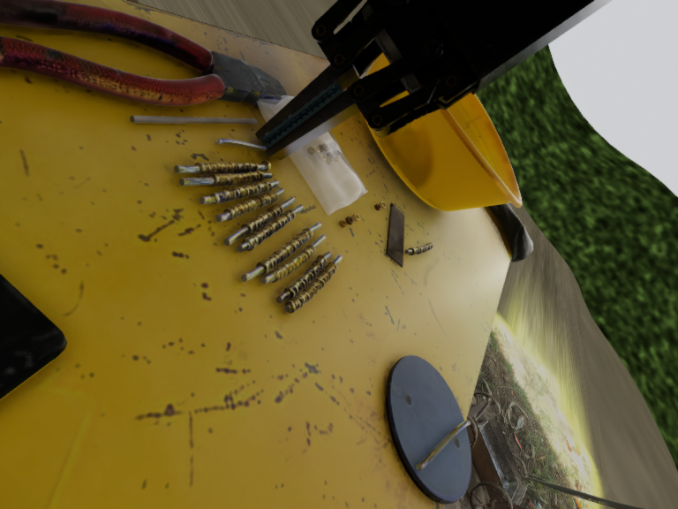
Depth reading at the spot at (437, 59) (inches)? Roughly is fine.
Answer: 9
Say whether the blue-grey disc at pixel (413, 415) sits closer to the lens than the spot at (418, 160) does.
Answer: yes
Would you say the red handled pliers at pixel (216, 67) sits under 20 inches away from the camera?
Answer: yes
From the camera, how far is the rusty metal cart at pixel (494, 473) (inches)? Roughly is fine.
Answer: 66
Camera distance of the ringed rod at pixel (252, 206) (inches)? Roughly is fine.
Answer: 9
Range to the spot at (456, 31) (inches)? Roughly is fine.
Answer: 9
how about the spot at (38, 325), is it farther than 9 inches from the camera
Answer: no
